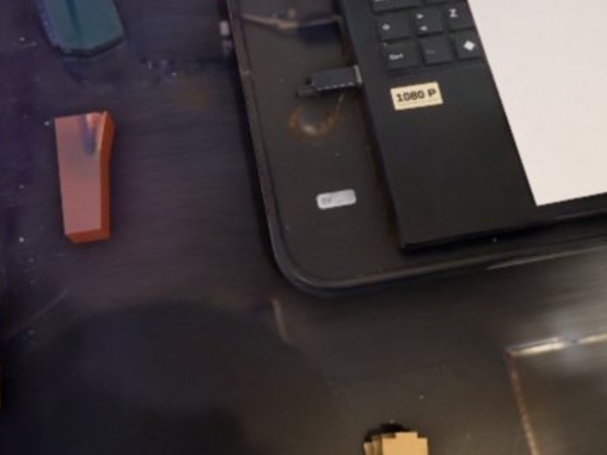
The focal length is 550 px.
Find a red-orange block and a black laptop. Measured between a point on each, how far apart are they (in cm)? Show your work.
Red-orange block: at (83, 163), depth ≈ 29.5 cm
Black laptop: at (395, 45), depth ≈ 29.6 cm
Difference in the image plane ≈ 17.8 cm
Depth difference = 29.6 − 29.5 = 0.1 cm
Distance = √(difference in the image plane² + depth difference²) = √(17.8² + 0.1²) = 17.8 cm
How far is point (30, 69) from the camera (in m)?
0.325
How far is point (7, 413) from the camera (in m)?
0.278
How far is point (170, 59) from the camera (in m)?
0.330
